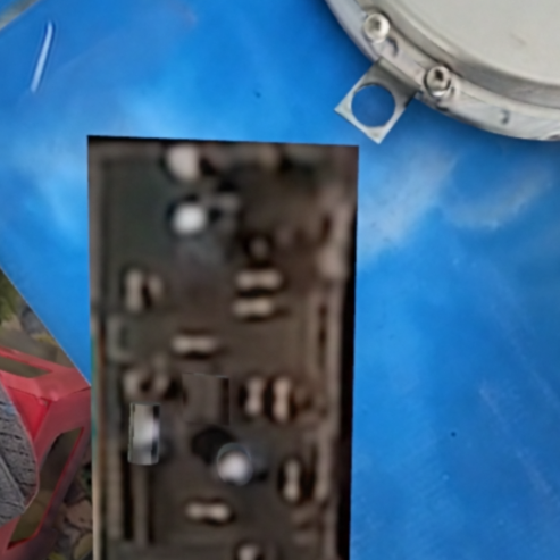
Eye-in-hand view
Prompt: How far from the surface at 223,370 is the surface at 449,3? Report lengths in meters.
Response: 0.15 m

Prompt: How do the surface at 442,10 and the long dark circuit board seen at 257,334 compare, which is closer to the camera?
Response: the long dark circuit board seen at 257,334

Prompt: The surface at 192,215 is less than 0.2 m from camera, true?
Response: yes

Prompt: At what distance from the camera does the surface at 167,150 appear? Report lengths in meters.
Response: 0.11 m

